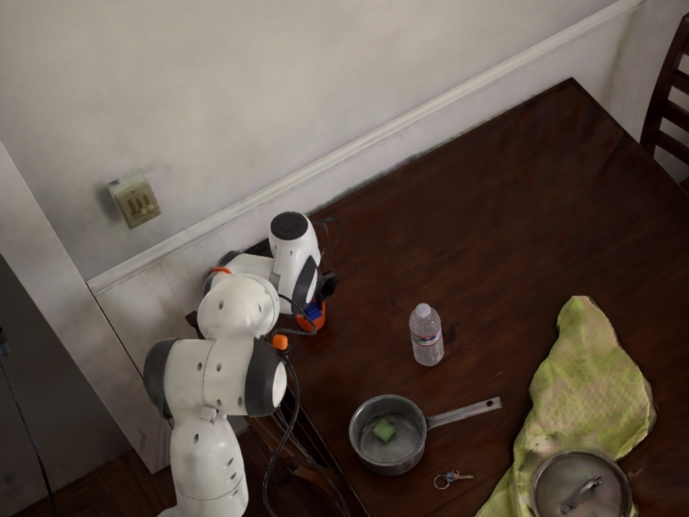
[request] Verify: the surface at <328, 511> has smaller depth from the camera than the yellow green towel at <612, 410>. Answer yes or no.
[reply] no
[request] Looking at this photo, what's the depth of the surface at <346, 475>? In feet, please.
[reply] 7.9 feet
[request] Quick one: depth of the clear water bottle at <431, 339>? In feet, please.
[reply] 7.9 feet
[request] What's the distance to the steel pot at <408, 445> from the camera position? In feet, please.
[reply] 7.9 feet
[request] Using depth, how far is the surface at <402, 12> from the clear water bottle at <431, 339>? In feet, please.
[reply] 2.2 feet
